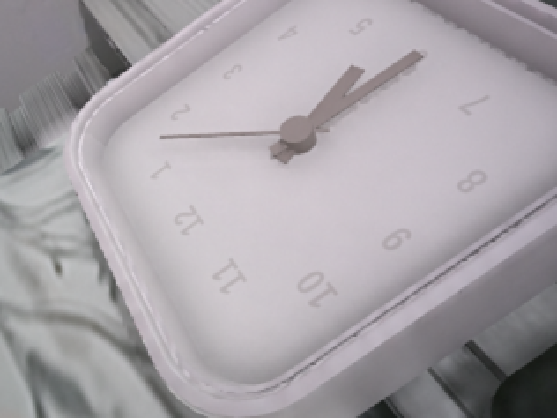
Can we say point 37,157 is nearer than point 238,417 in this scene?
No

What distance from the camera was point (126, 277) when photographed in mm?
83

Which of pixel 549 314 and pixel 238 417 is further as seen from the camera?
pixel 549 314

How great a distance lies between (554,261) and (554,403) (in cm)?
2.2

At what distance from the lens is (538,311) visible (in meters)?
0.106

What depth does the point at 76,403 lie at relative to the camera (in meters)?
0.112

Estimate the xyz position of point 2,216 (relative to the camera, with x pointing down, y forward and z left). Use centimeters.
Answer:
(0.2, 14.7, 9.0)

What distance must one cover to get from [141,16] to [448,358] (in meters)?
0.160

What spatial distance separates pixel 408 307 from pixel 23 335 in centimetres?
10.3

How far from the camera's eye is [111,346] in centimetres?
11.8

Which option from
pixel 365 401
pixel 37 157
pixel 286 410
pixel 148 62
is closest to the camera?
pixel 286 410

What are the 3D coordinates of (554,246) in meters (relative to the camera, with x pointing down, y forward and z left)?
(0.005, 0.078, -0.038)

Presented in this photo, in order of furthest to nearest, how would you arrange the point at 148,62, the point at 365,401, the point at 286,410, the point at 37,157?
the point at 37,157 → the point at 148,62 → the point at 365,401 → the point at 286,410

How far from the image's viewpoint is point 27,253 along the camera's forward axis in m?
0.137

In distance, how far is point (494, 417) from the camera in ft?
0.288

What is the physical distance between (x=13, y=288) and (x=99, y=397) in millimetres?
45

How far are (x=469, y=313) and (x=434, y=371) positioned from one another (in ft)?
0.094

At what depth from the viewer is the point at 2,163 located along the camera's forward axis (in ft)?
0.620

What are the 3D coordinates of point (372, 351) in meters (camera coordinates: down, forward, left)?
(0.019, 0.070, -0.012)

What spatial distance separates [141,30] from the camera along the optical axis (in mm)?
184

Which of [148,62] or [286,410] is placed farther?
[148,62]

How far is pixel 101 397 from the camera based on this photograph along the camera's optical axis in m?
0.112
